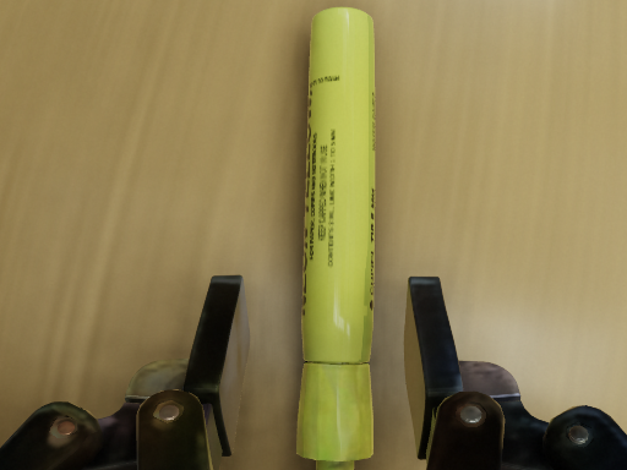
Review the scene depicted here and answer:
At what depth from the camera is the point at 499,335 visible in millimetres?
164

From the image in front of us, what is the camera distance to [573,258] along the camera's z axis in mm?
166

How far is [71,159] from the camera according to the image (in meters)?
0.18

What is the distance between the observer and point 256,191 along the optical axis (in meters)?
0.17

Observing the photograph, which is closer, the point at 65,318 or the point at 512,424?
the point at 512,424

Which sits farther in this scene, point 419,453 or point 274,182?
point 274,182

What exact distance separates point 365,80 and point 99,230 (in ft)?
0.28

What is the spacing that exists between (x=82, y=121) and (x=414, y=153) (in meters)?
0.10

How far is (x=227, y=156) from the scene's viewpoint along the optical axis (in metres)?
0.18

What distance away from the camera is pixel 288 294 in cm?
17.0

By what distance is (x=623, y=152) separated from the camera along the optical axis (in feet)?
0.56

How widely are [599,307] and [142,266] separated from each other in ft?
0.41

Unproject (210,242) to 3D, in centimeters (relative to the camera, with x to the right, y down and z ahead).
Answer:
(-2.8, 0.2, 17.3)

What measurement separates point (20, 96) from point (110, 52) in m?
0.03

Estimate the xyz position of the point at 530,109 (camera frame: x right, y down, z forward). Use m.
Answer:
(0.062, -0.035, 0.173)

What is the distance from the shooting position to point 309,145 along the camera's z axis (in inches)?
6.38
